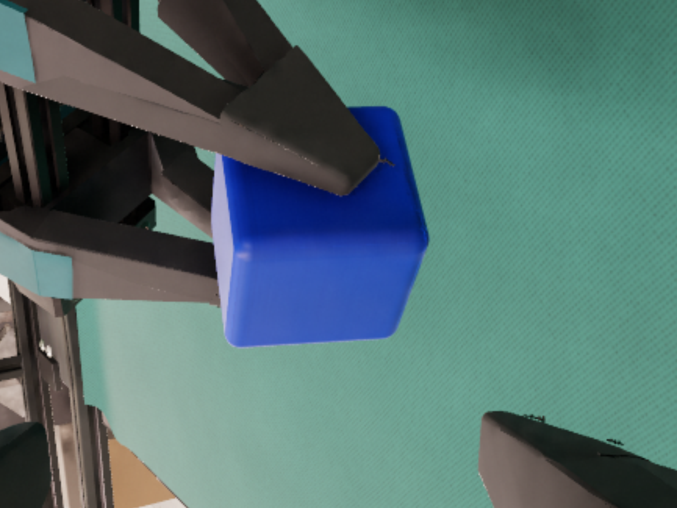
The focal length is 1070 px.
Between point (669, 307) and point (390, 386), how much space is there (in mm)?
138

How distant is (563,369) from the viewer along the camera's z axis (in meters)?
0.290

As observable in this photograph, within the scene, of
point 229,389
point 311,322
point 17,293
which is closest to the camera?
point 311,322

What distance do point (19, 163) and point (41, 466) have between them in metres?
0.119

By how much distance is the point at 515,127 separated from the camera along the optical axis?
0.963ft

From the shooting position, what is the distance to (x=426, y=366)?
351 mm

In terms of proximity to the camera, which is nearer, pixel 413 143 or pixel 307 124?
pixel 307 124

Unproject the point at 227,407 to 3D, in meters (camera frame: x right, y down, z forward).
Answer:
(-0.054, 0.075, 0.515)

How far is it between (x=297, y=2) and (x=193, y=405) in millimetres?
248

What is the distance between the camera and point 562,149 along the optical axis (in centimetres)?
27.8

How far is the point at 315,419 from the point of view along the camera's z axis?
431 millimetres

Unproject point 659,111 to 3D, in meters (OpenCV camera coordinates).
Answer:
(0.072, -0.032, 0.248)

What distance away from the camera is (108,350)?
0.689 meters

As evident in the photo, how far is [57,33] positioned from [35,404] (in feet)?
2.392

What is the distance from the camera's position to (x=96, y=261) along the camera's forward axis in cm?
26.1

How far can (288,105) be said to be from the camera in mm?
215

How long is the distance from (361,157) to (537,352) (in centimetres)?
10.6

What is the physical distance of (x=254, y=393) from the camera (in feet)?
1.584

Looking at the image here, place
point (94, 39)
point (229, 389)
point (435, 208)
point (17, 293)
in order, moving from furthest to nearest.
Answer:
point (17, 293) → point (229, 389) → point (435, 208) → point (94, 39)

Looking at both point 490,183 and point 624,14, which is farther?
point 490,183

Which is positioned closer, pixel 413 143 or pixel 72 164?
pixel 72 164

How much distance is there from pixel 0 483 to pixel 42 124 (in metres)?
0.130

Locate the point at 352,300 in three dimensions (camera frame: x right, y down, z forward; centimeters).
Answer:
(0.3, 1.0, 23.0)
